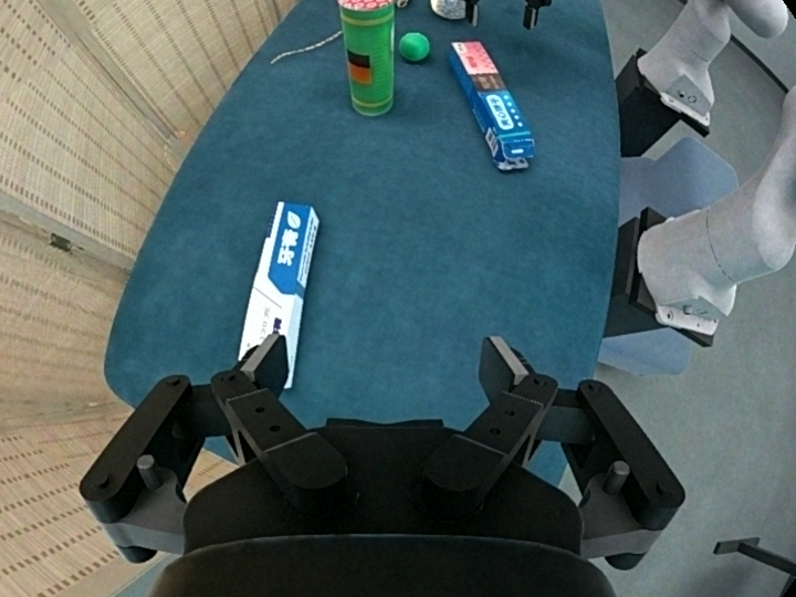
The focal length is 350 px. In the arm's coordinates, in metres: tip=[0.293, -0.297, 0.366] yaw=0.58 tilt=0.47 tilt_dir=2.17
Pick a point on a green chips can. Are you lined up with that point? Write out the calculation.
Green chips can: at (369, 69)
Going straight down, the gripper lands at: (384, 358)
Gap right in the image ≈ -0.021 m
Gap up in the image ≈ 0.363 m
Image right, in the arm's axes = (cos(yaw), sin(yaw)) = (cos(0.58), sin(0.58)) = (0.836, 0.548)
Image up, in the arm's axes = (-sin(yaw), cos(yaw)) = (-0.548, 0.836)
Move = gap right × image right + gap up × image up = -0.021 × (0.836, 0.548) + 0.363 × (-0.548, 0.836) = (-0.216, 0.292) m
New position = tip + move = (0.293, -0.297) + (-0.216, 0.292) = (0.077, -0.005) m
Distance to move = √((-0.216)² + 0.292²) = 0.363 m
Lined up (within 0.02 m)? 0.363 ≥ 0.02, so no
